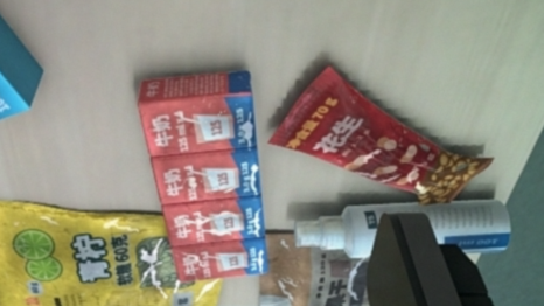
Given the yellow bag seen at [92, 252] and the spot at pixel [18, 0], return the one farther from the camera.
yellow bag seen at [92, 252]

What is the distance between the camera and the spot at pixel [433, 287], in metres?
0.094

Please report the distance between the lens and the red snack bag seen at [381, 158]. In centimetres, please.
46.9

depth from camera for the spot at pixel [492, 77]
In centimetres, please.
46.3

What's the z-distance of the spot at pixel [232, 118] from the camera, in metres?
0.430

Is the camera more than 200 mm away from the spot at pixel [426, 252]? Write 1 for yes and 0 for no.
0

